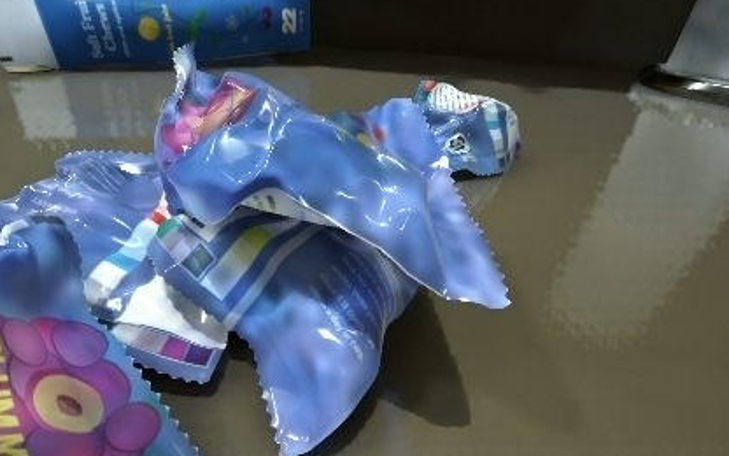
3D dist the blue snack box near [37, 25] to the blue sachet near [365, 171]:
0.340m
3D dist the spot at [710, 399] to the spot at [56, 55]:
0.401m
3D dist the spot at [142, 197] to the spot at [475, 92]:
0.326m
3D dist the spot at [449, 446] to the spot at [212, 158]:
0.068m
